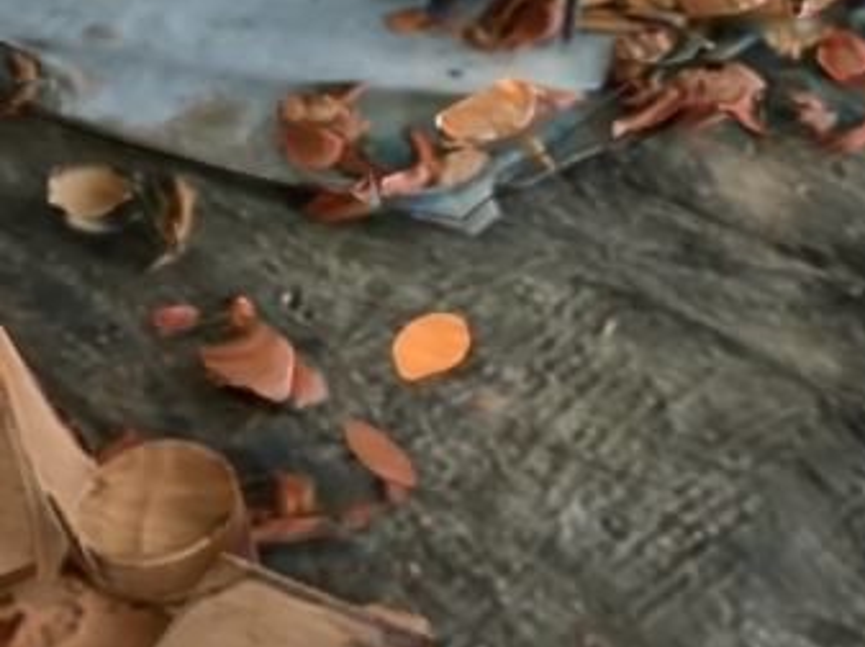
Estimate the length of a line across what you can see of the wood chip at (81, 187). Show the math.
Actual size ≈ 2.2 cm
Edge pixels: (49, 187), (136, 187)
Apparent size = 136 - 49 = 87 px
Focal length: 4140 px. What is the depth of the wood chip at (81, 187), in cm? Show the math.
Distance from the camera = focal length · actual size / apparent size = 4140 · 2.2 / 87 = 104.7 cm
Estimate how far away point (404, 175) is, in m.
1.038
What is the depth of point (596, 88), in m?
1.062
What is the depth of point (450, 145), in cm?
104.4
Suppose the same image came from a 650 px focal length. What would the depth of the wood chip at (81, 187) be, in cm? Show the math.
Distance from the camera = focal length · actual size / apparent size = 650 · 2.2 / 87 = 16.4 cm
